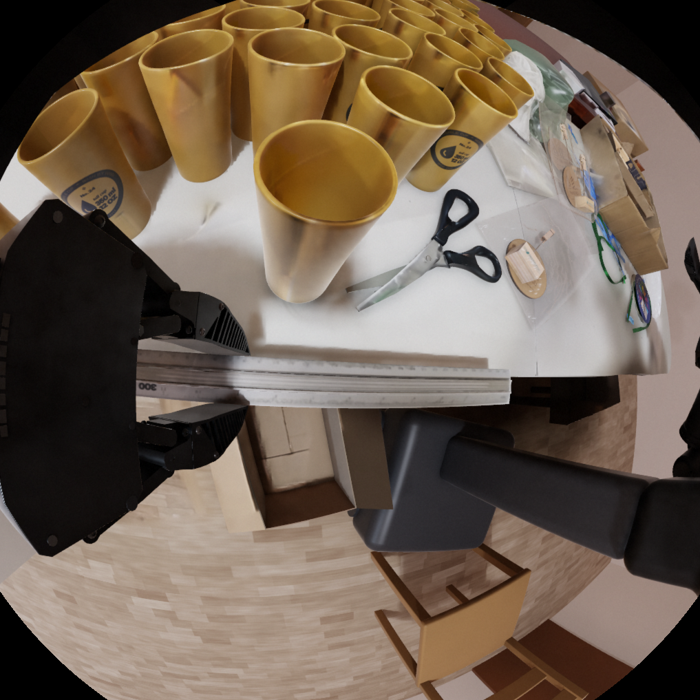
Of point (429, 153) and the gold cup at (326, 165), nearest the camera position is the gold cup at (326, 165).
The distance separating the gold cup at (326, 165) and the silver ruler at (179, 373) is roughly 157 millimetres.
The clear bag at (546, 259) is at a depth of 290 millimetres.
The estimated depth of the silver ruler at (179, 373) from the camera is 168 millimetres.
